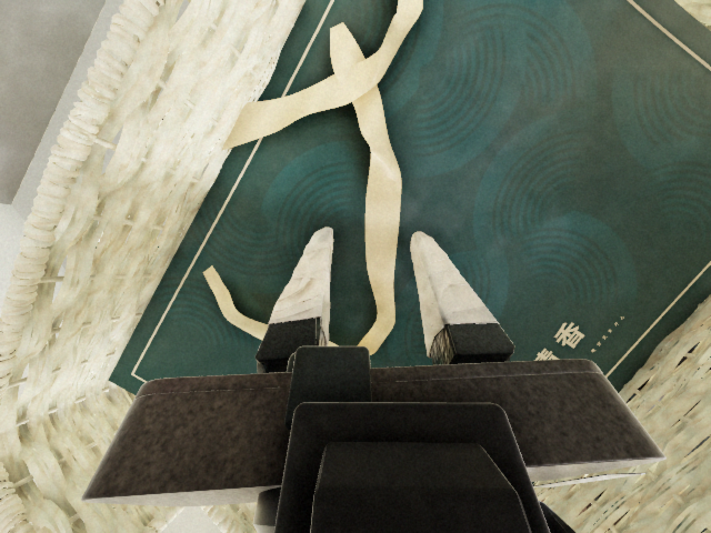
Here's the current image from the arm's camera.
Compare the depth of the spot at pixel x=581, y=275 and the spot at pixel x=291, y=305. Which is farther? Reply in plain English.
Measured from the camera, the farther of the spot at pixel x=581, y=275 and the spot at pixel x=291, y=305 is the spot at pixel x=581, y=275.
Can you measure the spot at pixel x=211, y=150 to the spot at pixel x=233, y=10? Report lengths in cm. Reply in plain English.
Measured point to point, the spot at pixel x=211, y=150 and the spot at pixel x=233, y=10 are 5.2 centimetres apart.
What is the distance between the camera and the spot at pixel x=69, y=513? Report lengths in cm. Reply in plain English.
The range from the camera to the spot at pixel x=69, y=513 is 10.6 centimetres.
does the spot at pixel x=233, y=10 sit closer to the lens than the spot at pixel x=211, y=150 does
Yes.
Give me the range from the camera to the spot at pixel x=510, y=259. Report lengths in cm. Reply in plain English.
The range from the camera to the spot at pixel x=510, y=259 is 13.0 centimetres.
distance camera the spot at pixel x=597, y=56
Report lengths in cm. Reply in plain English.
The z-distance from the camera to the spot at pixel x=597, y=56 is 11.3 centimetres.
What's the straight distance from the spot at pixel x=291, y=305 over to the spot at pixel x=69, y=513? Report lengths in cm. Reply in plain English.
The spot at pixel x=69, y=513 lies at a distance from the spot at pixel x=291, y=305 of about 14.1 centimetres.
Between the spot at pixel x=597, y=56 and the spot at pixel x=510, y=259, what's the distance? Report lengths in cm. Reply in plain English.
distance from the spot at pixel x=597, y=56 to the spot at pixel x=510, y=259 is roughly 9.8 centimetres
